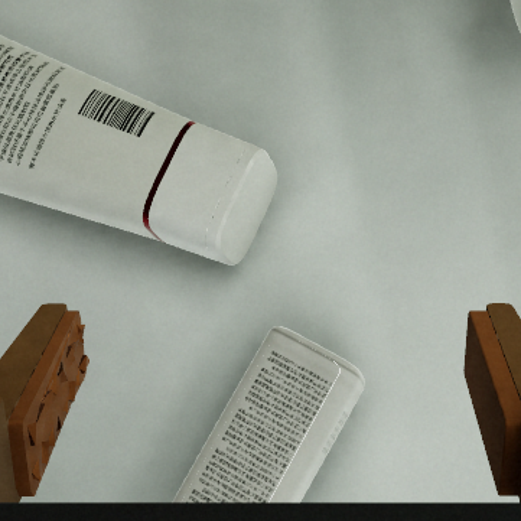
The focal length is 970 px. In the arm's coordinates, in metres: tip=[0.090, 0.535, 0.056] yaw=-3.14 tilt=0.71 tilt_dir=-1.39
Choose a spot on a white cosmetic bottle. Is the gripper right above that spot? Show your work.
White cosmetic bottle: pixel (311, 387)
Going straight down, the gripper lands at: (359, 432)
Error right in the image: about -0.010 m
Error up in the image: about 0.009 m
Image right, in the arm's axes = (cos(yaw), sin(yaw)) = (cos(-3.14), sin(-3.14)) = (-1.000, -0.002)
Image up, in the arm's axes = (-sin(yaw), cos(yaw)) = (0.002, -1.000)
Move = error right * image right + error up * image up = -0.010 * (-1.000, -0.002) + 0.009 * (0.002, -1.000) = (0.010, -0.009) m
New position = tip + move = (0.090, 0.535) + (0.010, -0.009) = (0.100, 0.526) m
Distance to move = sqrt(0.010^2 + (-0.009)^2) = 0.013 m
Lined up (within 0.02 m)? 0.013 < 0.02, so yes
